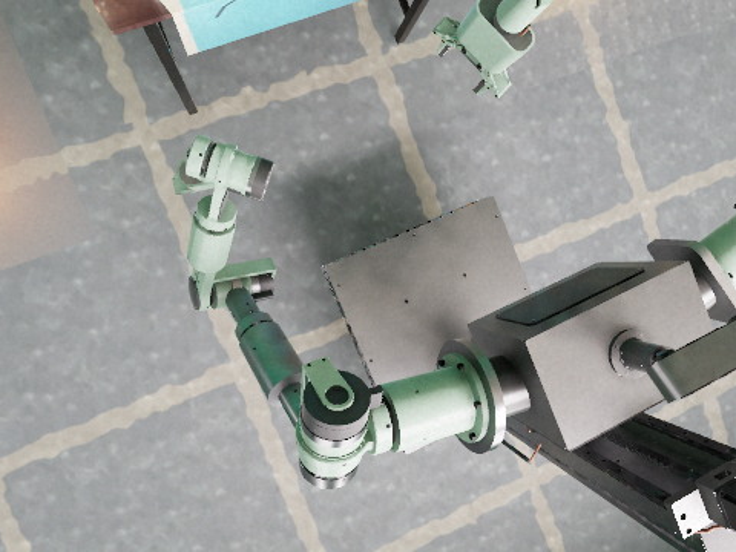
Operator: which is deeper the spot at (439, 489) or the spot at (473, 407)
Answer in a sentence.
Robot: Of the spot at (439, 489) and the spot at (473, 407), the one farther from the camera is the spot at (439, 489).
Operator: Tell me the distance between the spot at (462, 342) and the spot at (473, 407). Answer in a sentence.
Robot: In the real scene, the spot at (462, 342) and the spot at (473, 407) are separated by 91 millimeters, point to point.
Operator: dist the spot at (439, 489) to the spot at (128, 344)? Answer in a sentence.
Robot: The distance of the spot at (439, 489) from the spot at (128, 344) is about 1158 millimeters.
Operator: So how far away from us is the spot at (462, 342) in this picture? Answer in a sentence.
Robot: From the viewpoint of this photo, the spot at (462, 342) is 791 millimeters away.
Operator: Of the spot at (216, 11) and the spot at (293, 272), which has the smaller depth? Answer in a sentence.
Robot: Weighing the spot at (216, 11) against the spot at (293, 272) for camera distance, the nearer is the spot at (216, 11).
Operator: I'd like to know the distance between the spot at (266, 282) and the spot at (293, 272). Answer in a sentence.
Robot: Measured point to point, the spot at (266, 282) and the spot at (293, 272) are 856 millimeters apart.
